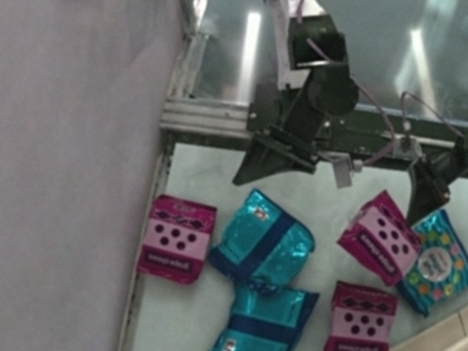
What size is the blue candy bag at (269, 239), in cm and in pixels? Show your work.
True span ≈ 17.7 cm
Edge pixels: (238, 282), (289, 213)
Apparent span = √((289 - 238)² + (282 - 213)²) = 86 px
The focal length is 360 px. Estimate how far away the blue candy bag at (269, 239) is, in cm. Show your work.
Distance from the camera = focal length · true span / apparent span = 360 · 17.7 / 86 = 74.1 cm
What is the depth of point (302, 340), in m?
0.651
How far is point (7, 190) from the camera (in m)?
0.334
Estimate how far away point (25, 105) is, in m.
0.353
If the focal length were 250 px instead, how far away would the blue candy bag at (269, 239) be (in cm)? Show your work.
Distance from the camera = focal length · true span / apparent span = 250 · 17.7 / 86 = 51.5 cm
